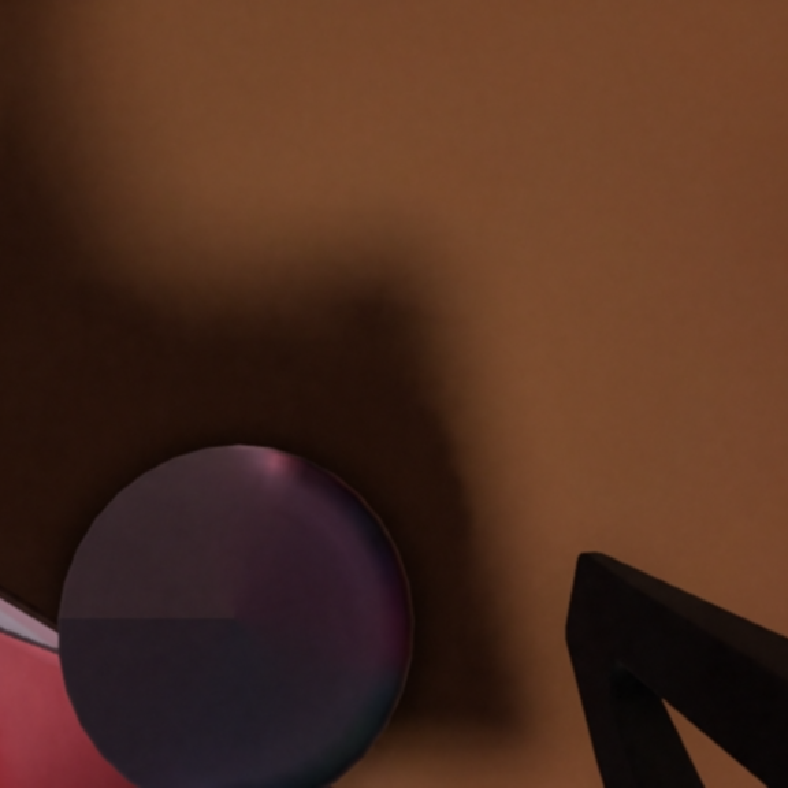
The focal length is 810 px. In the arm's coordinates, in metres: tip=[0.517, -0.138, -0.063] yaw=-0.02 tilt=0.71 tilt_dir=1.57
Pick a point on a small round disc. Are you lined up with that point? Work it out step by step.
Small round disc: at (207, 597)
Going straight down, the gripper lands at: (262, 597)
Offset right in the picture: about -0.009 m
Offset up in the picture: about 0.000 m
Picture right, in the arm's axes = (cos(yaw), sin(yaw)) = (cos(-0.02), sin(-0.02)) = (1.000, -0.020)
Picture up, in the arm's axes = (-sin(yaw), cos(yaw)) = (0.020, 1.000)
Move = offset right * picture right + offset up * picture up = -0.009 * (1.000, -0.020) + 0.000 * (0.020, 1.000) = (-0.009, 0.000) m
Target = tip + move = (0.517, -0.138) + (-0.009, 0.000) = (0.508, -0.138) m
Distance to move = sqrt((-0.009)^2 + 0.000^2) = 0.009 m
Lined up (within 0.02 m)? 0.009 < 0.02, so yes
